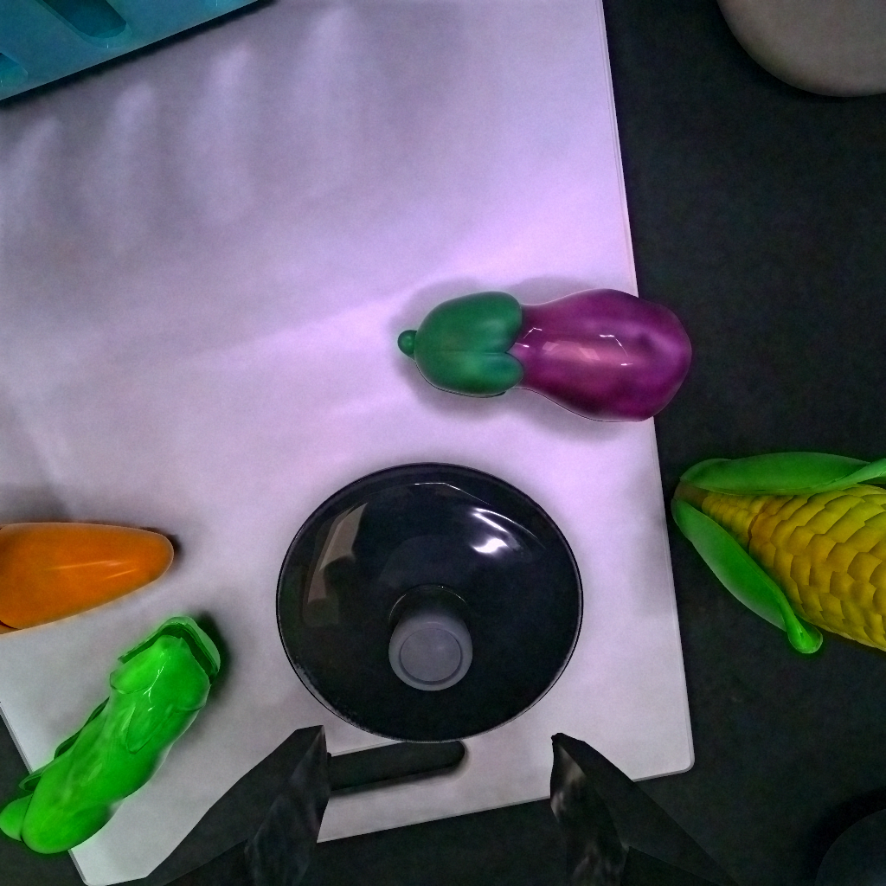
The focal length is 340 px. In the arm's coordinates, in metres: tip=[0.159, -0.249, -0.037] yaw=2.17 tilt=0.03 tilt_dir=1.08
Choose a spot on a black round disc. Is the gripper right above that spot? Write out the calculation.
Black round disc: pixel (397, 587)
Going straight down, the gripper lands at: (439, 674)
Error right in the picture ≈ -0.014 m
Error up in the picture ≈ 0.020 m
Picture right, in the arm's axes = (cos(yaw), sin(yaw)) = (cos(2.17), sin(2.17)) = (-0.564, 0.826)
Picture up, in the arm's axes = (-sin(yaw), cos(yaw)) = (-0.826, -0.564)
Move = error right × picture right + error up × picture up = -0.014 × (-0.564, 0.826) + 0.020 × (-0.826, -0.564) = (-0.009, -0.023) m
New position = tip + move = (0.159, -0.249) + (-0.009, -0.023) = (0.150, -0.272) m
Distance to move = √((-0.009)² + (-0.023)²) = 0.025 m
Lined up (within 0.02 m)? 0.025 ≥ 0.02, so no
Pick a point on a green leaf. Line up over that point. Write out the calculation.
Green leaf: pixel (728, 553)
Going straight down, the gripper lands at: (439, 674)
Error right in the picture ≈ 0.082 m
Error up in the picture ≈ 0.043 m
Picture right, in the arm's axes = (cos(yaw), sin(yaw)) = (cos(2.17), sin(2.17)) = (-0.564, 0.826)
Picture up, in the arm's axes = (-sin(yaw), cos(yaw)) = (-0.826, -0.564)
Move = error right × picture right + error up × picture up = 0.082 × (-0.564, 0.826) + 0.043 × (-0.826, -0.564) = (-0.082, 0.043) m
New position = tip + move = (0.159, -0.249) + (-0.082, 0.043) = (0.077, -0.206) m
Distance to move = √((-0.082)² + 0.043²) = 0.093 m
Lined up already (within 0.02 m)? 0.093 ≥ 0.02, so no
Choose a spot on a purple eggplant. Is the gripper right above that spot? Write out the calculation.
Purple eggplant: pixel (628, 371)
Going straight down, the gripper lands at: (439, 674)
Error right in the picture ≈ 0.048 m
Error up in the picture ≈ 0.094 m
Picture right, in the arm's axes = (cos(yaw), sin(yaw)) = (cos(2.17), sin(2.17)) = (-0.564, 0.826)
Picture up, in the arm's axes = (-sin(yaw), cos(yaw)) = (-0.826, -0.564)
Move = error right × picture right + error up × picture up = 0.048 × (-0.564, 0.826) + 0.094 × (-0.826, -0.564) = (-0.105, -0.013) m
New position = tip + move = (0.159, -0.249) + (-0.105, -0.013) = (0.054, -0.262) m
Distance to move = √((-0.105)² + (-0.013)²) = 0.106 m
Lined up (within 0.02 m)? 0.106 ≥ 0.02, so no
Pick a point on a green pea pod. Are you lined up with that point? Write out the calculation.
Green pea pod: pixel (124, 766)
Going straight down, the gripper lands at: (439, 674)
Error right in the picture ≈ -0.100 m
Error up in the picture ≈ -0.029 m
Picture right, in the arm's axes = (cos(yaw), sin(yaw)) = (cos(2.17), sin(2.17)) = (-0.564, 0.826)
Picture up, in the arm's axes = (-sin(yaw), cos(yaw)) = (-0.826, -0.564)
Move = error right × picture right + error up × picture up = -0.100 × (-0.564, 0.826) + (-0.029) × (-0.826, -0.564) = (0.080, -0.066) m
New position = tip + move = (0.159, -0.249) + (0.080, -0.066) = (0.239, -0.315) m
Distance to move = √(0.080² + (-0.066)²) = 0.104 m
Lined up (within 0.02 m)? 0.104 ≥ 0.02, so no
